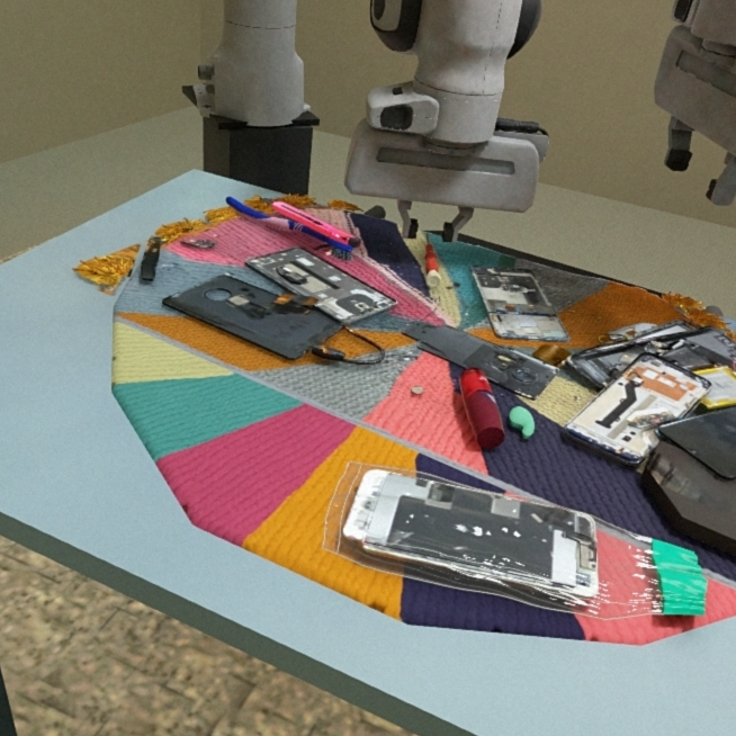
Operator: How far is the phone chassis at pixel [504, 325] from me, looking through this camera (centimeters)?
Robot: 79.4
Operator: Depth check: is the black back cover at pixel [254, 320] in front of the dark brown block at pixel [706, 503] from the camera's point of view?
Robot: No.
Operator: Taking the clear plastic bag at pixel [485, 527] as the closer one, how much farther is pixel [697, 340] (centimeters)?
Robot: 26.9
